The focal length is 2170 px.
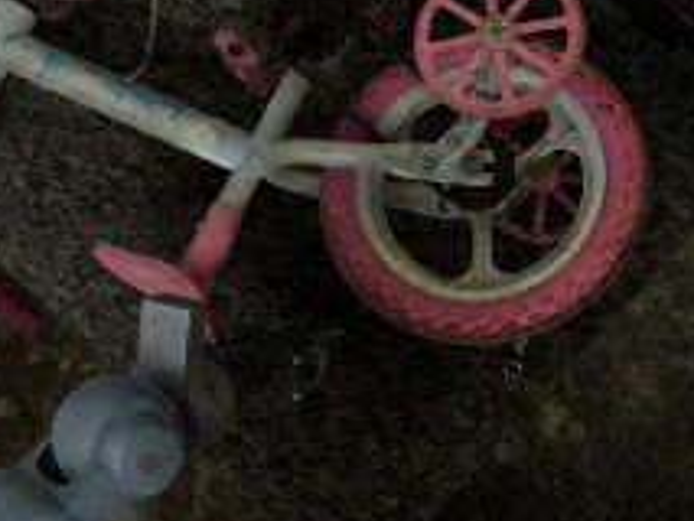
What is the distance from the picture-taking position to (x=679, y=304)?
9.177ft

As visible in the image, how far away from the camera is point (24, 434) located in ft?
9.101

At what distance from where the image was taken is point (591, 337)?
6.729ft

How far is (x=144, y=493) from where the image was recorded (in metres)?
1.558

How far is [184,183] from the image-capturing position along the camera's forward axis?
2064mm

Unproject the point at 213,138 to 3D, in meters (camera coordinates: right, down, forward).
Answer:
(-0.118, -0.108, 1.918)

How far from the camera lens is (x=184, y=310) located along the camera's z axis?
63.10 inches

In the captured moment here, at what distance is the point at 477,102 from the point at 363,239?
0.208 metres

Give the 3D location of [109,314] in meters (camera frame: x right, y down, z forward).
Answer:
(-0.226, 0.051, 2.049)

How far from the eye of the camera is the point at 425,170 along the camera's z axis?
5.994ft

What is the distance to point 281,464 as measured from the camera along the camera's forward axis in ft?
6.676

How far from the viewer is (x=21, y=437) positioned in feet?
9.100

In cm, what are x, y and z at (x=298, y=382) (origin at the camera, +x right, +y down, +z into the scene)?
(-3.9, 9.7, 172.4)
